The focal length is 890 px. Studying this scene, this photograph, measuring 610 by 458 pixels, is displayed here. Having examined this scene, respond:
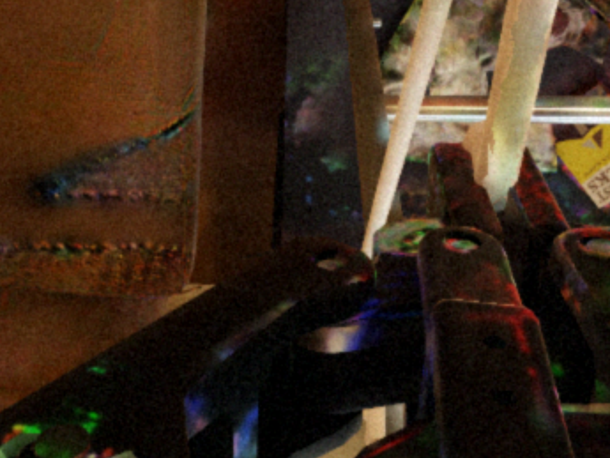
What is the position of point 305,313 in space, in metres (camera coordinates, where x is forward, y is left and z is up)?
(0.110, 0.000, -0.010)

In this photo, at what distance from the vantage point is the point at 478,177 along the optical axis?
0.483 feet

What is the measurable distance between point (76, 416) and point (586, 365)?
7.2cm

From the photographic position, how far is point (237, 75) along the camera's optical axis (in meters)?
1.636

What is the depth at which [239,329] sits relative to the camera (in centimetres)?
10.4

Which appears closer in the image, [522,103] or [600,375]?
[600,375]

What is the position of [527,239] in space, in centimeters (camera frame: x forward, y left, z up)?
(13.3, -3.3, -0.2)

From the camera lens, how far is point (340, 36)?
3.583 ft

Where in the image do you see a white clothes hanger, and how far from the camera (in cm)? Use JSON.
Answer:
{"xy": [526, 43], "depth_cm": 12.9}

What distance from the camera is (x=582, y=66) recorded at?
1116mm

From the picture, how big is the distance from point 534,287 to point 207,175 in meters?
1.661

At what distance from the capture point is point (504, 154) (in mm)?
142

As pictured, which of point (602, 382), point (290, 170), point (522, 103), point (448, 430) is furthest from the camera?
point (290, 170)

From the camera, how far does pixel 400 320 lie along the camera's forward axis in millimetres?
119

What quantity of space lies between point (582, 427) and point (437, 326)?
1.8 centimetres

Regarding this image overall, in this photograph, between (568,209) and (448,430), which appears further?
(568,209)

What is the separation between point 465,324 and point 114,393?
0.038m

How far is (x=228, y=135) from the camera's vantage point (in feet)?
5.633
